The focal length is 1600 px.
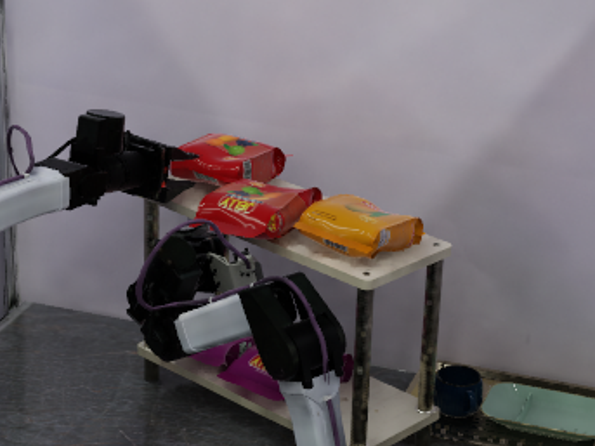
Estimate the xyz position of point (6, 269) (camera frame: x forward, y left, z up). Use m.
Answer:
(2.994, 0.533, -0.087)

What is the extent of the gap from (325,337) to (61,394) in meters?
0.814

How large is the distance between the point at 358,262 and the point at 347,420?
0.938 ft

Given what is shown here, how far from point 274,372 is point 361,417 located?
0.424 meters

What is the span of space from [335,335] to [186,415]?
679 mm

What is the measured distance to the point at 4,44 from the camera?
284.1cm

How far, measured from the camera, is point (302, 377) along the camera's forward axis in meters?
1.968

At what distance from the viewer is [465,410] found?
2601mm

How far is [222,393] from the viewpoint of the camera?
2572mm

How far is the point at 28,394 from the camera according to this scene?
2.669 m

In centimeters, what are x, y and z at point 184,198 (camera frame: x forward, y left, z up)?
(254.9, 17.7, 3.8)

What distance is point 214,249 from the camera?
7.404 ft

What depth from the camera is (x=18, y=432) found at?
2553mm

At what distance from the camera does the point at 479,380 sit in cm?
261.0

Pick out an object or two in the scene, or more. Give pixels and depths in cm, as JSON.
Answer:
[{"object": "light green dish", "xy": [533, 419], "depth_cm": 261.1}, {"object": "orange candy bag", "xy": [363, 231], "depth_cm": 230.6}]
